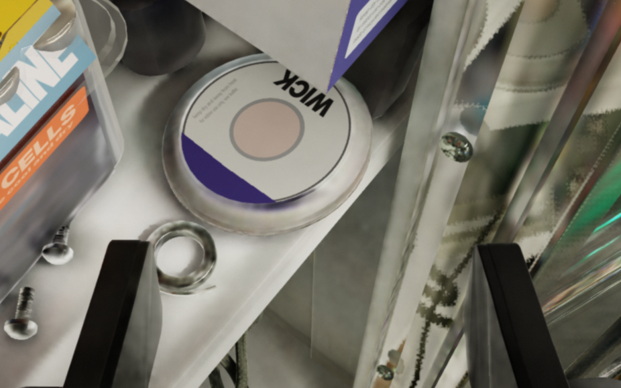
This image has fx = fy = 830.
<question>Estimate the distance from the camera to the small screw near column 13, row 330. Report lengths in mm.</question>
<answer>about 166 mm</answer>
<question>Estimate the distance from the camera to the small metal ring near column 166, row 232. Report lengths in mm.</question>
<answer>about 179 mm</answer>
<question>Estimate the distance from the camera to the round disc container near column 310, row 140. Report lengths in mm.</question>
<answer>about 178 mm</answer>
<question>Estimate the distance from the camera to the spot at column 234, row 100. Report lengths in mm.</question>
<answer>about 182 mm</answer>
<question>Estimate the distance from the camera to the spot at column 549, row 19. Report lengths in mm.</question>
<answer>about 133 mm</answer>
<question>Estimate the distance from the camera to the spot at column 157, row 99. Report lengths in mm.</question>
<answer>about 199 mm</answer>
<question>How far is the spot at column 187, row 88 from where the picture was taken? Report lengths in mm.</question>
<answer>about 200 mm</answer>
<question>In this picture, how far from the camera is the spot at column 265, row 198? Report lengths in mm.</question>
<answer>about 173 mm</answer>
